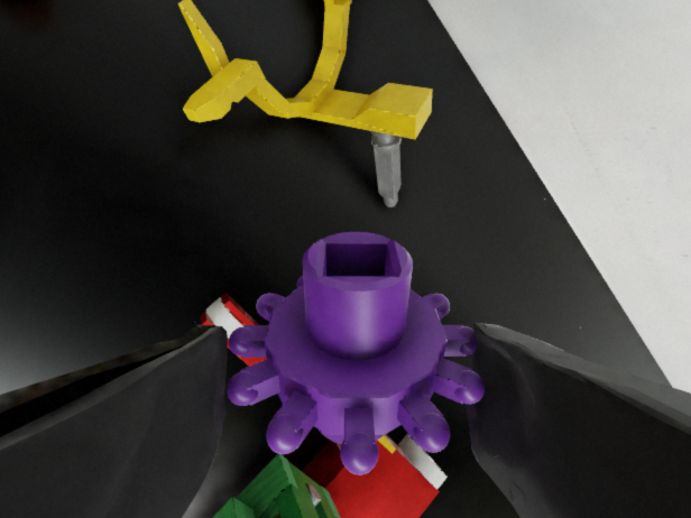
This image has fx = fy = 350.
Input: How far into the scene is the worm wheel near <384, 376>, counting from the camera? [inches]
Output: 2.4 inches, roughly.
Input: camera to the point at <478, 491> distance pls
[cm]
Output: Maybe 35.6 centimetres.
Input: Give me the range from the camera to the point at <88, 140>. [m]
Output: Looks like 0.170 metres.
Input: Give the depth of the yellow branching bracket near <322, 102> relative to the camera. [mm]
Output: Somewhere near 195 millimetres.
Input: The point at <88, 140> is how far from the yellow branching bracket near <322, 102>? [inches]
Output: 4.7 inches
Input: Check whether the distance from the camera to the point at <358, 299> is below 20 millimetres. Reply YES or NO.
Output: NO
